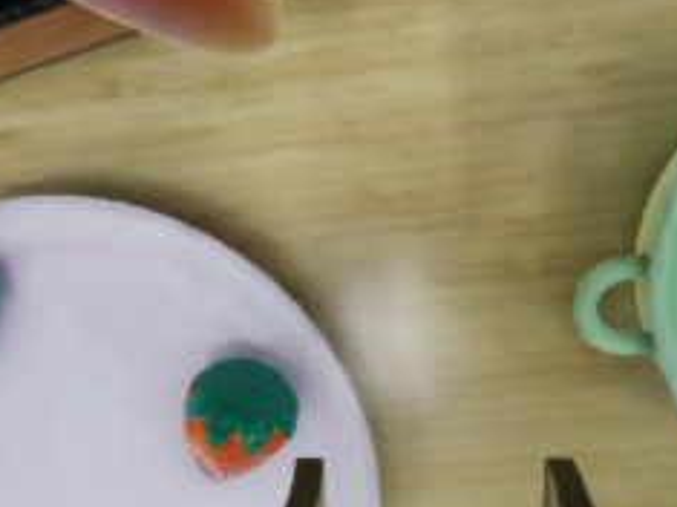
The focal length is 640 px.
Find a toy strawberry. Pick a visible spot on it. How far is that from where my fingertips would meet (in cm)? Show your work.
Where the fingertips would meet: at (433, 485), depth ~ 17.0 cm
Toy strawberry: at (220, 430), depth ~ 23.0 cm
Ahead = object depth - fingertip depth = 23.0 - 17.0 = 6.0 cm
Right of the fingertips ~ -7.3 cm
Down from the fingertips ~ 0.2 cm
Total distance = sqrt(ahead**2 + right**2 + down**2) = sqrt(6.0**2 + (-7.3)**2 + 0.2**2) = 9.5 cm
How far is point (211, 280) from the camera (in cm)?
26.7
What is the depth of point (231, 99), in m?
0.258
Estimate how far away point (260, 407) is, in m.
0.241
